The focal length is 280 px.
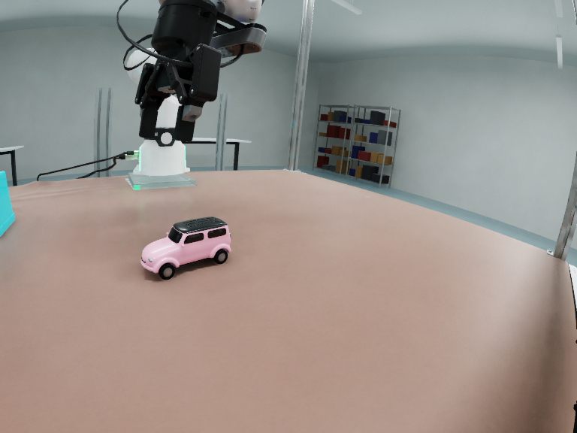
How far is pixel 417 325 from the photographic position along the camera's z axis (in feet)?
0.871

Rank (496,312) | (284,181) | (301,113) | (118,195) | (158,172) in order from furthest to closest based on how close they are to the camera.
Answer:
1. (301,113)
2. (284,181)
3. (158,172)
4. (118,195)
5. (496,312)

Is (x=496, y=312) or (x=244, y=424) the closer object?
(x=244, y=424)

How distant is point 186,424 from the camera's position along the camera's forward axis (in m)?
0.139

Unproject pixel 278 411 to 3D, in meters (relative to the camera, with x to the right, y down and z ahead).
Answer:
(-0.007, 0.134, 0.161)

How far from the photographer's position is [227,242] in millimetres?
365

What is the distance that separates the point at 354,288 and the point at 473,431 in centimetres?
22.4

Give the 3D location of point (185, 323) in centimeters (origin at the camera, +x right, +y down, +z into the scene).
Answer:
(-9.7, 10.1, 24.0)

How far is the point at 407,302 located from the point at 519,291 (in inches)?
9.02

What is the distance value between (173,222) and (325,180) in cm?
76.3

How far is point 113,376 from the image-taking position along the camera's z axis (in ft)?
0.523

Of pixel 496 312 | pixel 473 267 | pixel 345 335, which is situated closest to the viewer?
pixel 345 335

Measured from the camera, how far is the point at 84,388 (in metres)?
0.140

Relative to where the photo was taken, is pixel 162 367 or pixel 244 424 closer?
pixel 244 424

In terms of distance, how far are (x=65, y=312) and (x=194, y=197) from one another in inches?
19.63

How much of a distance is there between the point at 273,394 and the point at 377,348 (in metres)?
0.109

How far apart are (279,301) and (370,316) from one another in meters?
0.101

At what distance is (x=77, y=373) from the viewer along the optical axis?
0.149m

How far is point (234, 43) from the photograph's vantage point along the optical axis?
1.013 ft

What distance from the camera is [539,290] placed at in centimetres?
33.2

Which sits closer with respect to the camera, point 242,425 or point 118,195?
point 242,425

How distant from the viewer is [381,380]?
19.2cm

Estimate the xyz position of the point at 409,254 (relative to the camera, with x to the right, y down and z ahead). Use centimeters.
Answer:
(21.3, 6.6, 45.8)
